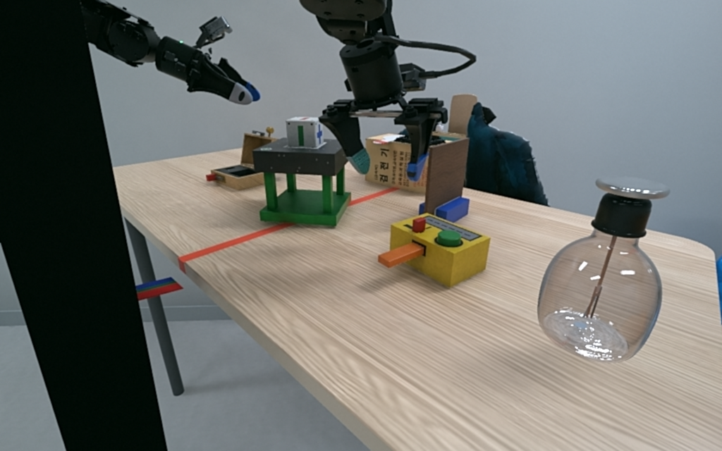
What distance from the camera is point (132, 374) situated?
0.40 meters

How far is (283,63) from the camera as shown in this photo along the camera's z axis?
1.17 m

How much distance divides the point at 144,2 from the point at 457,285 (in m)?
1.28

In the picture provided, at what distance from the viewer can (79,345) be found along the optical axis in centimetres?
35.7

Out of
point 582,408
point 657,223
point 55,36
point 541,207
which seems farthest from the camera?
point 657,223

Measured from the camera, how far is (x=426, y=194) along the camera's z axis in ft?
1.78

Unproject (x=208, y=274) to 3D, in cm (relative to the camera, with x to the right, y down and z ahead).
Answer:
(-18.8, 6.0, 42.9)

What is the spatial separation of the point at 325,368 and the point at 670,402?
10.47 inches

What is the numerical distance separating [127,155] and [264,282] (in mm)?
1160

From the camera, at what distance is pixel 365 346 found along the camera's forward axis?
31.6 centimetres

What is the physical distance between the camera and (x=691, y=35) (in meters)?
1.20

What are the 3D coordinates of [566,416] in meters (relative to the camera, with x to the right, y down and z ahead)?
(0.149, 0.138, 0.252)

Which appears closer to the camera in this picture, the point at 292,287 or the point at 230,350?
the point at 292,287

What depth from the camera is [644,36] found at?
3.926ft

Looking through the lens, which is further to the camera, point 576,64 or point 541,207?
point 576,64

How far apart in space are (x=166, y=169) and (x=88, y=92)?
2.148ft

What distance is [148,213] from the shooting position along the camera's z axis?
2.024ft
